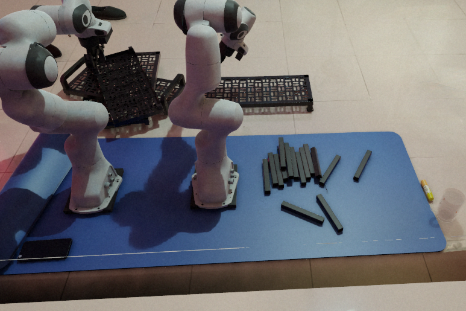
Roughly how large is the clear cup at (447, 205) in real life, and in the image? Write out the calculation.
True span ~ 13.0 cm
Endpoints: (437, 216), (462, 192)
Span in the image = sqrt((462 - 437)**2 + (216 - 192)**2) = 35 px
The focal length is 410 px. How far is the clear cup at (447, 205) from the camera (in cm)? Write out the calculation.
Distance from the camera = focal length * true span / span in the image = 410 * 13.0 / 35 = 152.3 cm
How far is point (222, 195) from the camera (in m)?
1.53
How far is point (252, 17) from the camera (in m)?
1.74
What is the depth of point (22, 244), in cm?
143.0
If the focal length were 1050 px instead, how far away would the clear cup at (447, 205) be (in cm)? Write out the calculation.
Distance from the camera = focal length * true span / span in the image = 1050 * 13.0 / 35 = 390.0 cm
